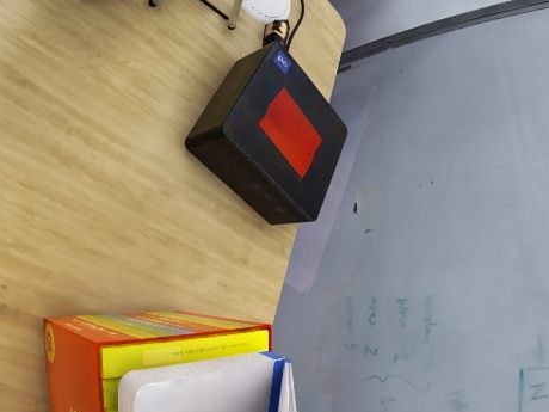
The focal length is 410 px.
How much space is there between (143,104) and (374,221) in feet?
2.276

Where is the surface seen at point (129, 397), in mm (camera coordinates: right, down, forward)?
(-58, 74, 142)

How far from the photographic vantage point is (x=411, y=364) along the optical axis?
0.722 meters

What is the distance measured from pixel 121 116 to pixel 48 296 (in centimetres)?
13.3

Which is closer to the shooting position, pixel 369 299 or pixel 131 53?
pixel 131 53

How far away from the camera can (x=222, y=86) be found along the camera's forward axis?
1.090 feet

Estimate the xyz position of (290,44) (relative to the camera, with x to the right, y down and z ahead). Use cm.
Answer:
(1.6, -17.4, 42.1)

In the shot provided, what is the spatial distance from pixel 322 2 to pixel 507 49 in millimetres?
560

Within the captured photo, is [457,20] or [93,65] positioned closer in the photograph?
[93,65]

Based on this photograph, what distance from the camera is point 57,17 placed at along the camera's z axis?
242 mm

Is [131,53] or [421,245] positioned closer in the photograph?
[131,53]

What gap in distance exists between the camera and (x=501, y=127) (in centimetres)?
74.6

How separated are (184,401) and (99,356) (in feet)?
0.134

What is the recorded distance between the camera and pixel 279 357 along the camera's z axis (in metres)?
0.201

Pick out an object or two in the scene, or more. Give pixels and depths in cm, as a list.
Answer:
- black box [279,145]: 31.4 cm

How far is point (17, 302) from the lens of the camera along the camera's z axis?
208 millimetres

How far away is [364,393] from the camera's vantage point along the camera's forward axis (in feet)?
2.518

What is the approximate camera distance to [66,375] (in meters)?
0.182
